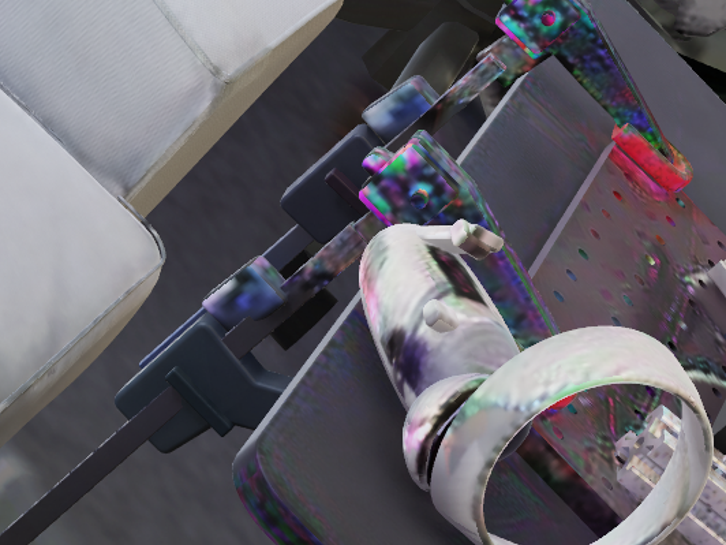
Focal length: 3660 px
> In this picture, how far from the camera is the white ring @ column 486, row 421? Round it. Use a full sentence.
The camera sees the white ring @ column 486, row 421 at a depth of 1.2 m.
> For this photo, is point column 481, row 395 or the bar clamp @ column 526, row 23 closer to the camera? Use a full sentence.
Between the bar clamp @ column 526, row 23 and point column 481, row 395, the nearer to the camera turns out to be point column 481, row 395.
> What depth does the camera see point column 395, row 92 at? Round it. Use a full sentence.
From the lens, point column 395, row 92 is about 1.6 m away.
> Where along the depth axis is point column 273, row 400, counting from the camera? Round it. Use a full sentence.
Relative to the camera, point column 273, row 400 sits at a depth of 1.3 m.
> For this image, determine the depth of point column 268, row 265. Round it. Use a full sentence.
The distance between the camera and point column 268, row 265 comes out to 1.3 m.
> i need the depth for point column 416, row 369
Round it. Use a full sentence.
The camera is separated from point column 416, row 369 by 1.2 m.
